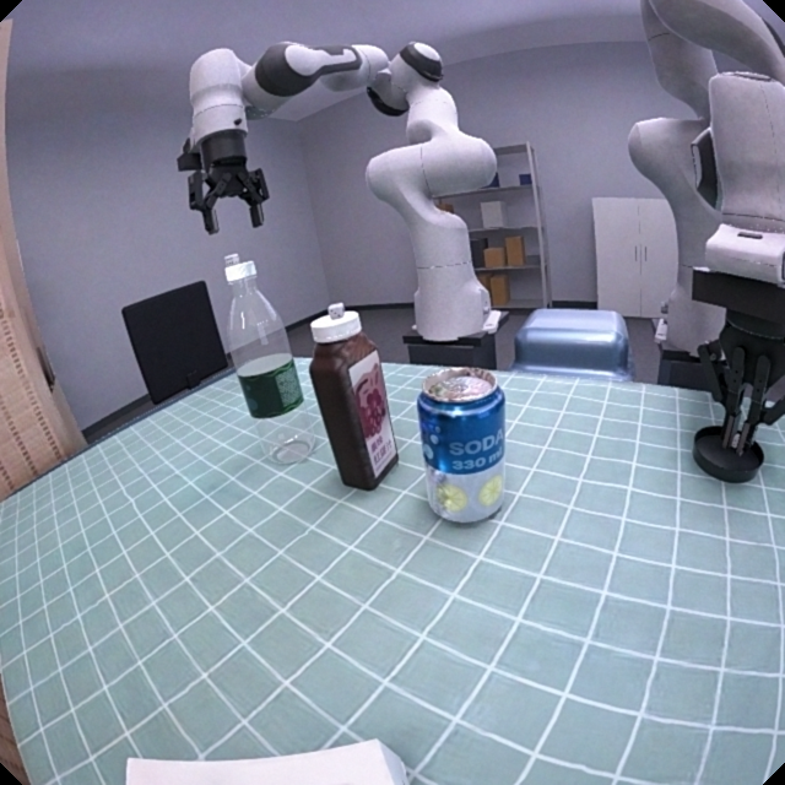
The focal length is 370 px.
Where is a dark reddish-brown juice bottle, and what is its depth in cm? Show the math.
Location: (366, 427)
Edge pixels: (323, 422), (388, 405)
Apparent size = sqrt((388 - 323)^2 + (422 - 405)^2) = 67 px
True size ≈ 6.3 cm
Distance = focal length * true size / apparent size = 370 * 6.3 / 67 = 34.8 cm
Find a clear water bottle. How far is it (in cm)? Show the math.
Location: (266, 405)
Edge pixels: (237, 378), (294, 362)
Apparent size = sqrt((294 - 237)^2 + (378 - 362)^2) = 59 px
True size ≈ 6.2 cm
Distance = focal length * true size / apparent size = 370 * 6.2 / 59 = 38.9 cm
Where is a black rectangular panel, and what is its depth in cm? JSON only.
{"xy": [157, 335], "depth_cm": 133.0}
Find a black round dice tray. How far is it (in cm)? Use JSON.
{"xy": [703, 442], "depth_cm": 28.8}
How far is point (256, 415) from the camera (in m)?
0.38
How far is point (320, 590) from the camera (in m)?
0.24
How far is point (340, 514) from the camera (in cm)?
31.6
